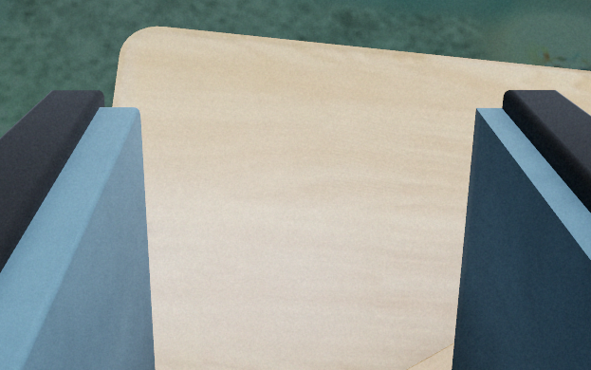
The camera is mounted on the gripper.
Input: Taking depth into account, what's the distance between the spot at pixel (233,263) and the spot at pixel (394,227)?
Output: around 0.109 m
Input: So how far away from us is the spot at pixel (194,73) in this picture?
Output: around 0.606 m
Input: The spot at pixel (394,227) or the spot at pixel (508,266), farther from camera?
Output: the spot at pixel (394,227)
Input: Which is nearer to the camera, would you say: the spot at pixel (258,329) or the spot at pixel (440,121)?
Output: the spot at pixel (258,329)
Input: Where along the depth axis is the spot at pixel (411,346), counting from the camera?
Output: around 0.540 m
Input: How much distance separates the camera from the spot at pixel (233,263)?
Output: around 0.548 m
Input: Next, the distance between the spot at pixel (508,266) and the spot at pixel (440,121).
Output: around 0.568 m
